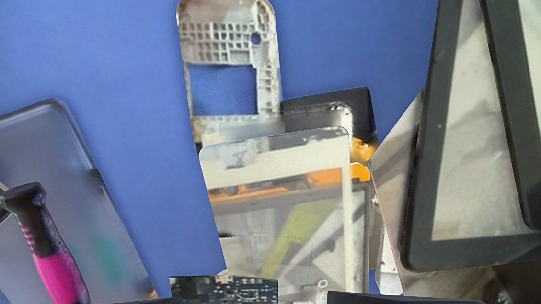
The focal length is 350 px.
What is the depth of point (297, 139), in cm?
13.6
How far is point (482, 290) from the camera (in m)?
0.19
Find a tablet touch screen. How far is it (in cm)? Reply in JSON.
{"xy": [457, 209], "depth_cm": 16.5}
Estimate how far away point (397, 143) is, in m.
0.16
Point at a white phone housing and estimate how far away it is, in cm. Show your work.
Location: (217, 85)
Opposite edges: (184, 75), (279, 62)
Size in the image = √((279 - 184)² + (75 - 62)²) = 96 px
Real size ≈ 4.3 cm
Distance from the camera = focal length × real size / size in the image = 350 × 4.3 / 96 = 15.7 cm
